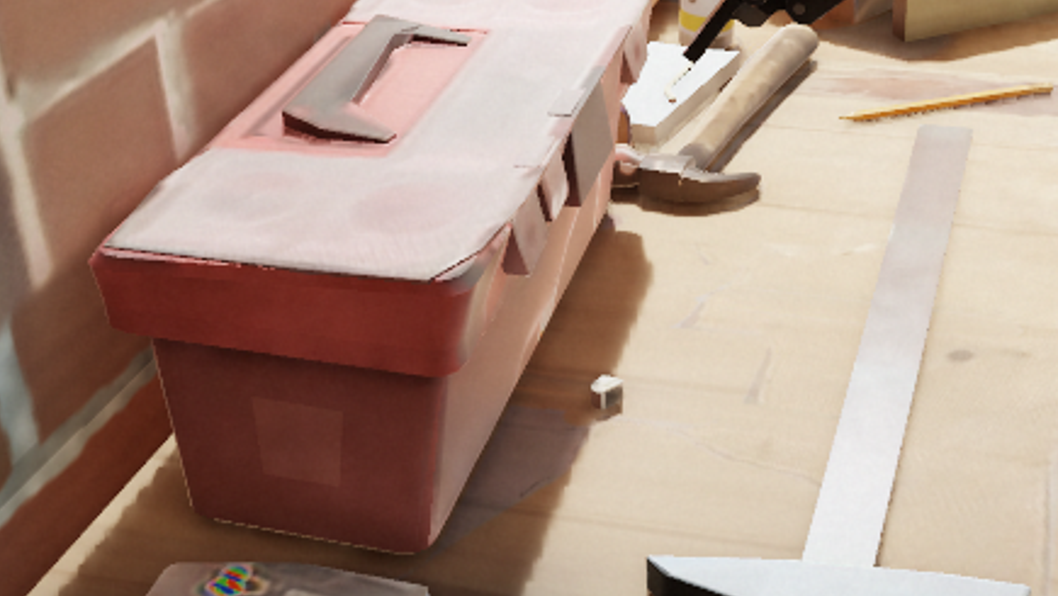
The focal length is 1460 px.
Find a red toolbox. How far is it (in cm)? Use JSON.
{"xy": [373, 368], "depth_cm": 62.9}
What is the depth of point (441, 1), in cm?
87.5
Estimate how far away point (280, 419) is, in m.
0.661
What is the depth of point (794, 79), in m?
1.100
